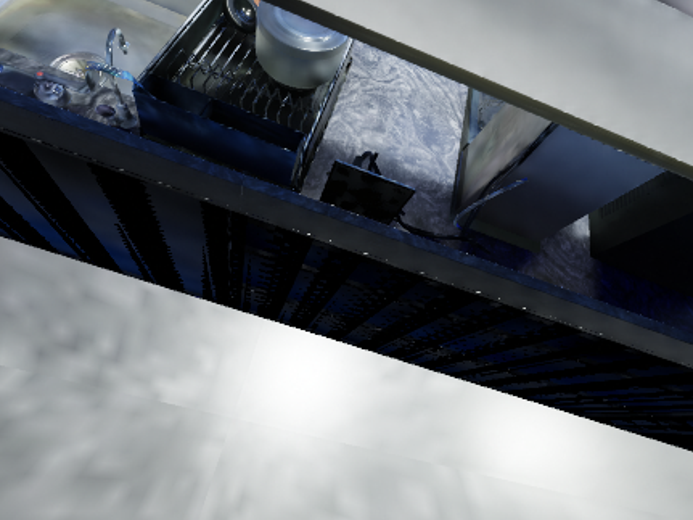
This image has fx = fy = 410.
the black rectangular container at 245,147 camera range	65.2 centimetres
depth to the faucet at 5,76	72.0 centimetres
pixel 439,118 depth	95.4 centimetres
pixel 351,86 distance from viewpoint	92.2 centimetres
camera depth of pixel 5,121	69.1 centimetres
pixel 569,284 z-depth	88.6 centimetres
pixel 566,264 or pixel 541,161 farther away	pixel 566,264
